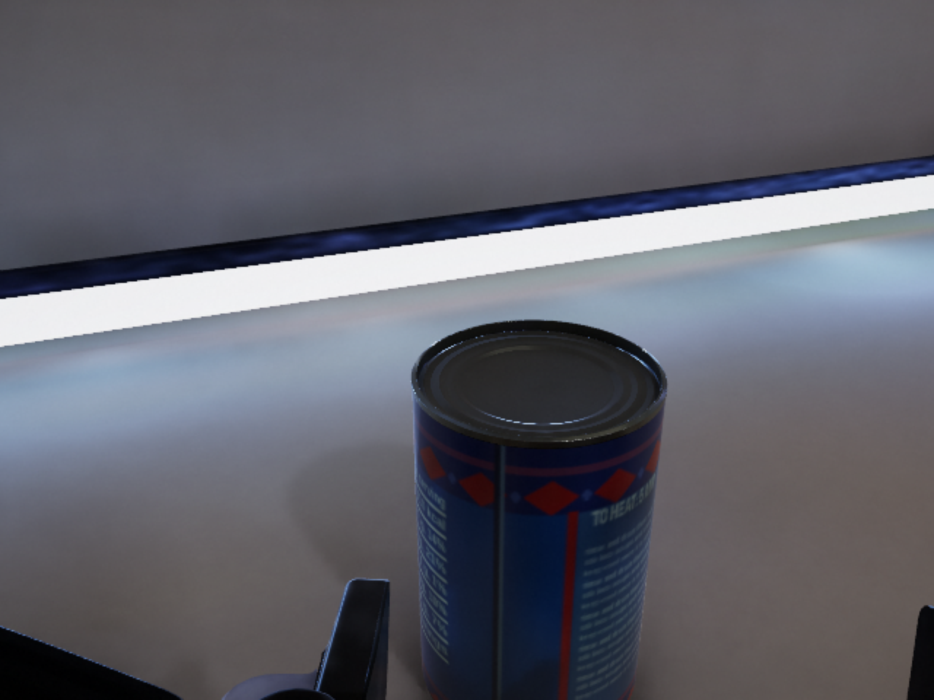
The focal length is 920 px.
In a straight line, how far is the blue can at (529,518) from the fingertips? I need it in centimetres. 8.1 cm
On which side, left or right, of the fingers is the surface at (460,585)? left
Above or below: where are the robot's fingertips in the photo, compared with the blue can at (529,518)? below
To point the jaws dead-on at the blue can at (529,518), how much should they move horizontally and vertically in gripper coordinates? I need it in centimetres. 1.6 cm to the left / 1.4 cm down
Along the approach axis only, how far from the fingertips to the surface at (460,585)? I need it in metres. 0.094 m
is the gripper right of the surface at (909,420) no
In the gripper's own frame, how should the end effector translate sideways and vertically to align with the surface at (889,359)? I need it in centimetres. 20.0 cm to the right / 2.6 cm down
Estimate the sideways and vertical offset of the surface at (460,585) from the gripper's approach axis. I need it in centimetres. 3.5 cm to the left / 4.0 cm down
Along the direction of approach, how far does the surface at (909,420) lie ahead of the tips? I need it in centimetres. 29.8 cm
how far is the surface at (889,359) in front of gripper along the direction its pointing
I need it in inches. 14.3 in
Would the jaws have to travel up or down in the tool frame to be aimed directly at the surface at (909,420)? down
